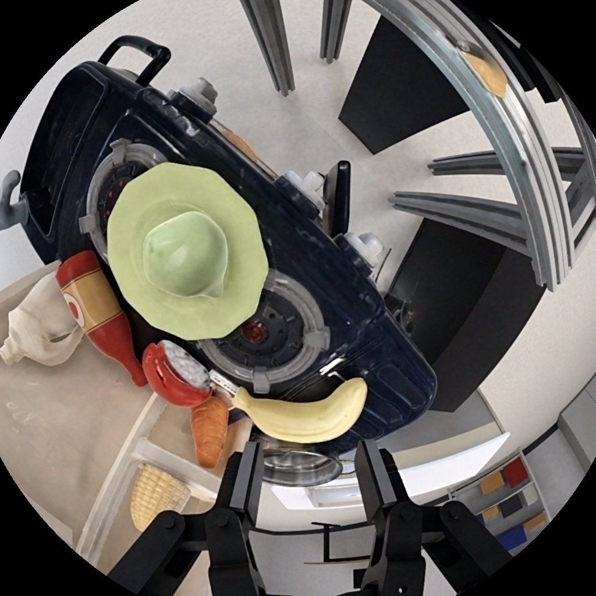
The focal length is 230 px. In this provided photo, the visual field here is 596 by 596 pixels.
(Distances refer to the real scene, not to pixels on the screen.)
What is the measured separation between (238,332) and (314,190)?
0.089 m

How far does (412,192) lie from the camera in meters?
0.447

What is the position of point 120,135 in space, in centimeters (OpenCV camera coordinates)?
(-10.6, -9.7, 8.6)

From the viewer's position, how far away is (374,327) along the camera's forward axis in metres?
0.135

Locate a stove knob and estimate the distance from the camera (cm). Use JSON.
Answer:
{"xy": [365, 248], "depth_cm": 11.6}

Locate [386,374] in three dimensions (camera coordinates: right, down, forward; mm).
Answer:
(62, 54, 150)

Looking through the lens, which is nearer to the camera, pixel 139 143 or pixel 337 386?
pixel 139 143

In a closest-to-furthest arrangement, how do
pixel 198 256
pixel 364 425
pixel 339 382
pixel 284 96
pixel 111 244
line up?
pixel 198 256 → pixel 111 244 → pixel 339 382 → pixel 364 425 → pixel 284 96

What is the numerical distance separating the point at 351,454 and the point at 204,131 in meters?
0.742

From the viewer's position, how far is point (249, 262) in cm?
10.2

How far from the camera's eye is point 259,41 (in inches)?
8.55

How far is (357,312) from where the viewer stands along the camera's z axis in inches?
5.15

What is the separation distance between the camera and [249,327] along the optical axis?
128 millimetres

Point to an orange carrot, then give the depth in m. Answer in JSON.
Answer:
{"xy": [204, 417], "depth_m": 0.152}

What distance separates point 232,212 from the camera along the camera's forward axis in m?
0.091

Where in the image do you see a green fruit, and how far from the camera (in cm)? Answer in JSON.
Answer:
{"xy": [184, 259], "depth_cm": 7.5}

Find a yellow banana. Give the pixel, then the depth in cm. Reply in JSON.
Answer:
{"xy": [312, 422], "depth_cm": 13.9}

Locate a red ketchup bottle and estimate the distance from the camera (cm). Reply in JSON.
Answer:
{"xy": [81, 290], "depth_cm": 10.1}

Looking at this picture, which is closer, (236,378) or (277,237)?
(277,237)

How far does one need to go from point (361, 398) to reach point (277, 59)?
0.536 meters

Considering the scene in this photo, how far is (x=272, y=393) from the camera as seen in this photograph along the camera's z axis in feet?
0.531

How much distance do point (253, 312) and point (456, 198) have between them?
35.9cm
